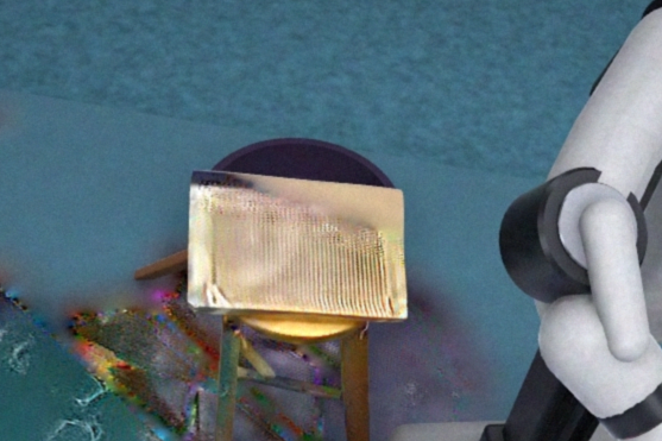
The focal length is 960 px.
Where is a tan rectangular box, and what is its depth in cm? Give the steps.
Pixel: (262, 254)
Endpoints: (189, 241), (403, 251)
Size in the image = sqrt((403 - 189)**2 + (251 - 241)**2) = 214 px
Real size ~ 33.6 cm
Depth = focal length * real size / size in the image = 960 * 33.6 / 214 = 150.7 cm
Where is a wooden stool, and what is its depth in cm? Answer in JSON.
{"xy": [329, 327], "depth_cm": 146.4}
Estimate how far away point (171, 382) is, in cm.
203.0
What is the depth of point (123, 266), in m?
2.197
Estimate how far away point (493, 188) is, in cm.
250.8
